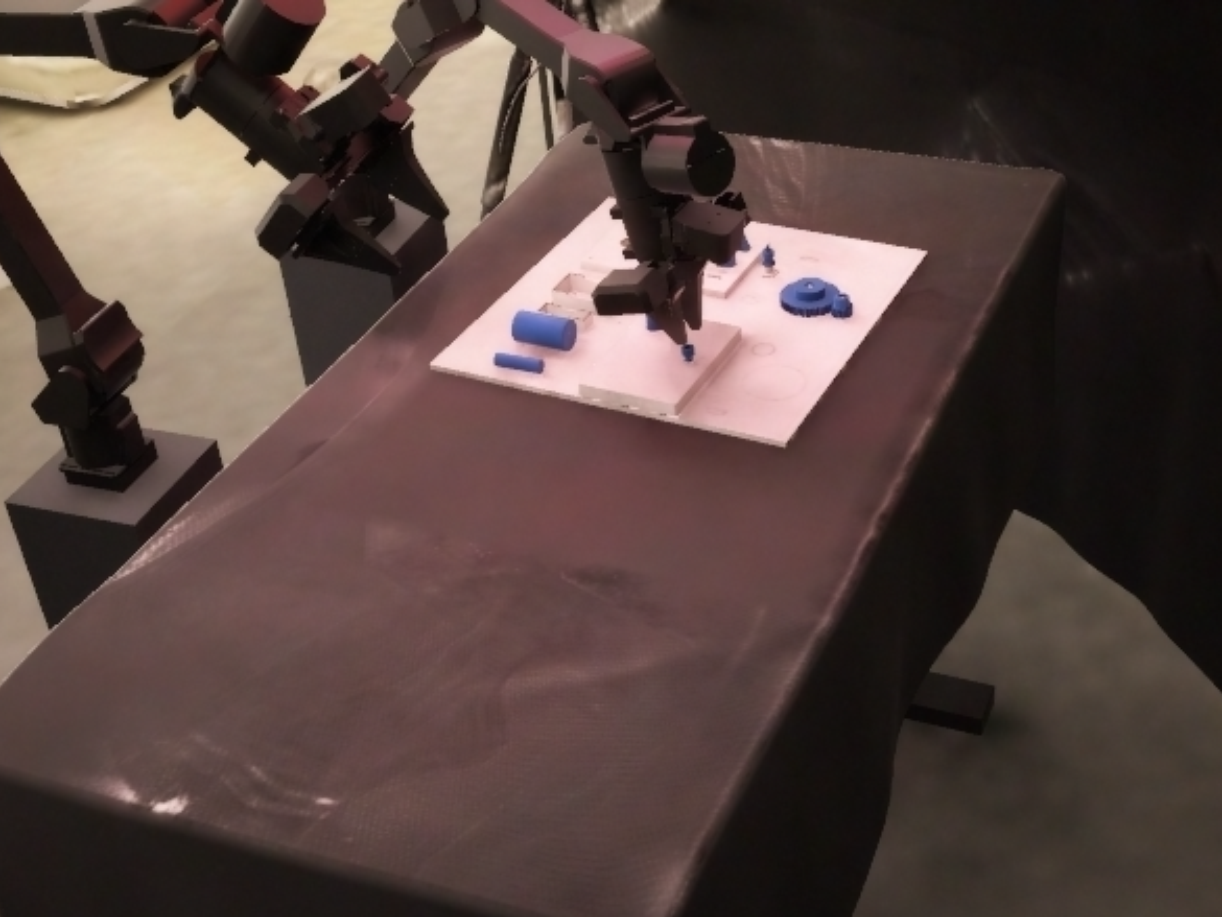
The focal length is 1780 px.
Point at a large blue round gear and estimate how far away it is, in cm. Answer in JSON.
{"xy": [794, 299], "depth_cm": 180.2}
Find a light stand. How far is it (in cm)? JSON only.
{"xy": [512, 103], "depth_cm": 222.8}
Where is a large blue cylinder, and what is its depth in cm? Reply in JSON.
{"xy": [560, 333], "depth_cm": 174.4}
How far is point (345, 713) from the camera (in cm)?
136.4
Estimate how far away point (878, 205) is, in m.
1.993
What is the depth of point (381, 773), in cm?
130.8
